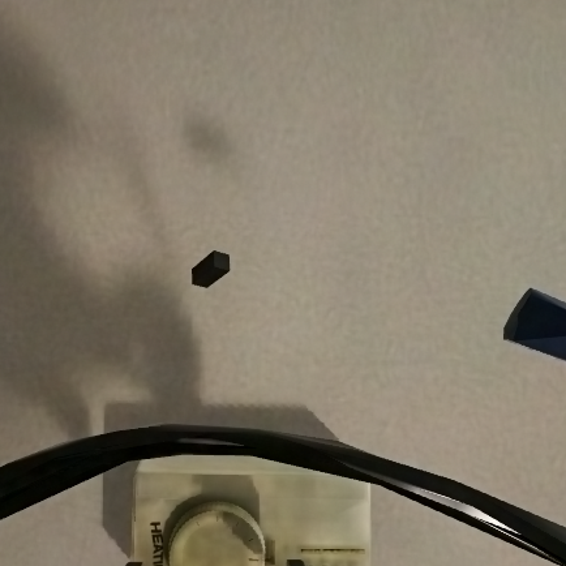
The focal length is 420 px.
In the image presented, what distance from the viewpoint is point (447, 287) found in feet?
0.839

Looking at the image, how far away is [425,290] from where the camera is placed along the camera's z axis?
0.833 ft

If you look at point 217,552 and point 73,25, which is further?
point 73,25

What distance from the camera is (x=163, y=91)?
9.77 inches

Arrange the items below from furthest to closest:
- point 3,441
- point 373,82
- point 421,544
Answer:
1. point 373,82
2. point 421,544
3. point 3,441

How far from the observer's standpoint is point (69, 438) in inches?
8.65

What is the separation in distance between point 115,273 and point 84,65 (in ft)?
0.409

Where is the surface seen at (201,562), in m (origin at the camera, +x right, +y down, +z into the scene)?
(-0.037, 0.125, 0.177)

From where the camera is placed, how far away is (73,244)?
232mm

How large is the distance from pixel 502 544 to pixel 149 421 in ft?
0.685

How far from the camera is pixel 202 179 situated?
0.245 meters

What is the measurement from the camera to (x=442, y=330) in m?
0.253

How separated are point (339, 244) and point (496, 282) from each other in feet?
0.302

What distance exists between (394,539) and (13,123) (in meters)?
0.323

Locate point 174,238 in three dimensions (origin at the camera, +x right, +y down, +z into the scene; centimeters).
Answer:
(-6.4, -2.6, 23.9)

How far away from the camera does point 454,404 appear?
9.79 inches

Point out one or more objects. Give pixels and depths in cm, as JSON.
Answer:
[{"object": "thermostat dial", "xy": [227, 532], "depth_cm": 18.0}]

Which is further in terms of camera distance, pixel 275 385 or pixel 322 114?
pixel 322 114
